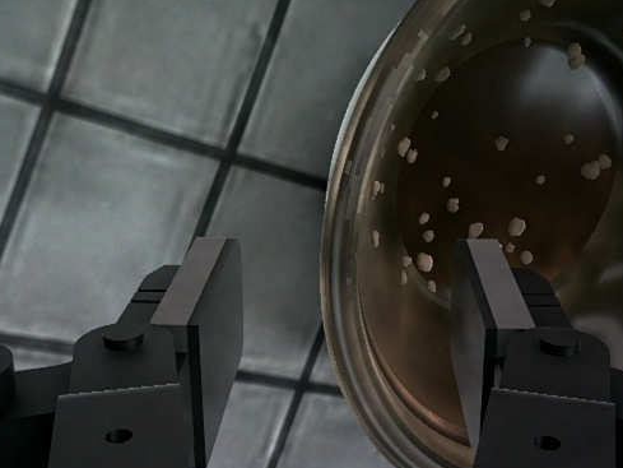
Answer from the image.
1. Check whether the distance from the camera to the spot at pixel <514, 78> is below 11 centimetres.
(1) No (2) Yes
(1) No
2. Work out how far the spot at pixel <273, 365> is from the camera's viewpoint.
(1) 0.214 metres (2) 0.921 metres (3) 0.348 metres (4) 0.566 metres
(1) 0.214 metres
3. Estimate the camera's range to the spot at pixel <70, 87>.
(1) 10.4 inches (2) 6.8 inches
(2) 6.8 inches
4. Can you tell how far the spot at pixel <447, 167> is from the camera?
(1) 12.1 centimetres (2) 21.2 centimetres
(2) 21.2 centimetres
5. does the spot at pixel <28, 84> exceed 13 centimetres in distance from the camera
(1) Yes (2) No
(1) Yes
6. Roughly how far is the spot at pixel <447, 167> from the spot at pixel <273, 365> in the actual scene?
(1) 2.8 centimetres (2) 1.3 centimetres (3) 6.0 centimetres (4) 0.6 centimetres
(3) 6.0 centimetres
